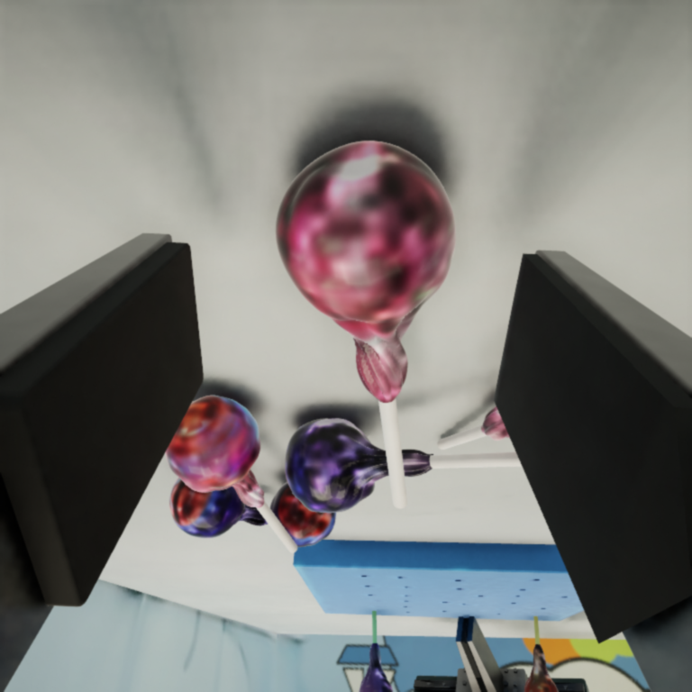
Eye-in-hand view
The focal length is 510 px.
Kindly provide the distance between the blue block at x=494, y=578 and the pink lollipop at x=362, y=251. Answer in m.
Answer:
approx 0.278 m
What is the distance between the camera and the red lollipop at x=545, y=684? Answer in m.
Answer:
Looks like 0.380 m.
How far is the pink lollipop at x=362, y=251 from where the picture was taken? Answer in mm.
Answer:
68 mm or so.
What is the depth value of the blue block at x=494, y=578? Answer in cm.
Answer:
Its depth is about 29.0 cm.
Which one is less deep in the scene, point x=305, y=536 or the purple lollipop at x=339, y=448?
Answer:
The purple lollipop at x=339, y=448 is nearer the lens.
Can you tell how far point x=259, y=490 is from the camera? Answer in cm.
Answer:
16.5 cm.
